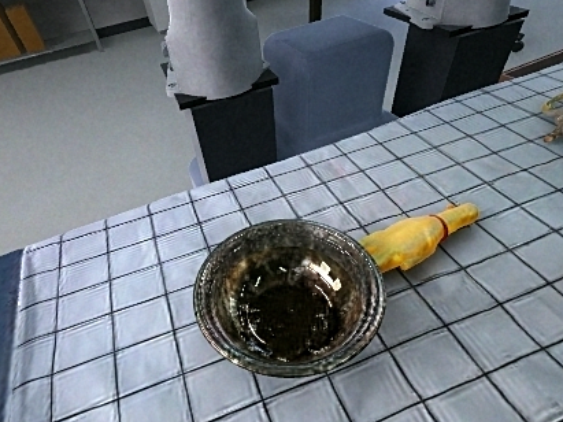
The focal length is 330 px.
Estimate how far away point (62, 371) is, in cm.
25.1
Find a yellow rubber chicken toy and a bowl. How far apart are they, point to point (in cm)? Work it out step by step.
Yellow rubber chicken toy: at (397, 240), depth ≈ 25.9 cm
Bowl: at (288, 300), depth ≈ 26.7 cm
Gap across the image ≈ 9.9 cm
Depth gap = 26.7 − 25.9 = 0.8 cm
Distance = √(gap across the image² + depth gap²) = √(9.9² + 0.8²) = 9.9 cm
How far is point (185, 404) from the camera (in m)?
0.224
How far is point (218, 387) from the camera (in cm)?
23.0
